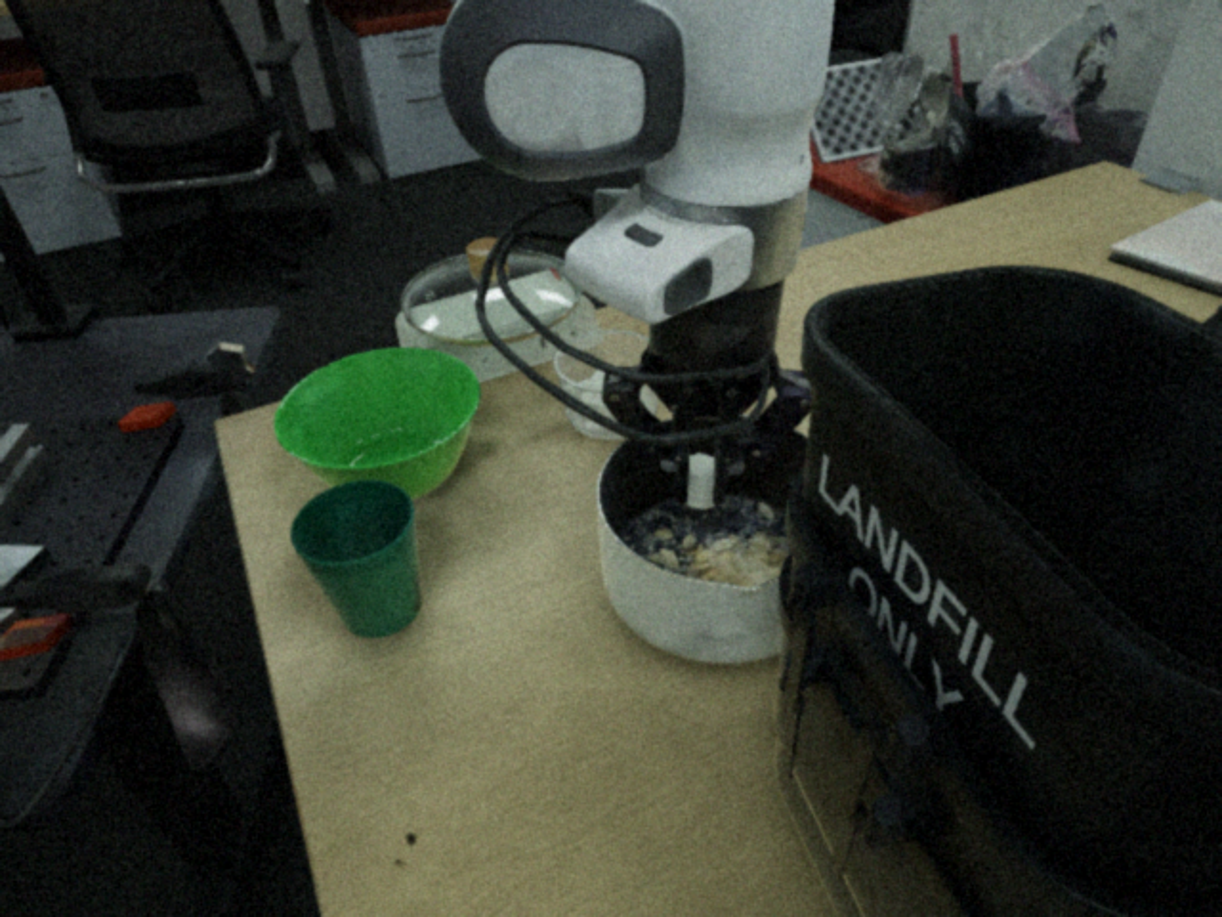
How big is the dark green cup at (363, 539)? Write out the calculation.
Real span ~ 10.3 cm
Edge pixels: (330, 488), (414, 619)
Span in the image = sqrt((414 - 330)**2 + (619 - 488)**2) = 156 px
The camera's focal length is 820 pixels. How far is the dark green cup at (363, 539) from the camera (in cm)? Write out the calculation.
Depth = focal length * real span / span in the image = 820 * 10.3 / 156 = 54.1 cm
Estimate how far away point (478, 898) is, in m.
0.415
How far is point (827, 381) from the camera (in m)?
0.262
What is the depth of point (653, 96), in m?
0.349
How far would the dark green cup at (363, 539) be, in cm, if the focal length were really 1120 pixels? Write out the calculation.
Depth = focal length * real span / span in the image = 1120 * 10.3 / 156 = 73.9 cm
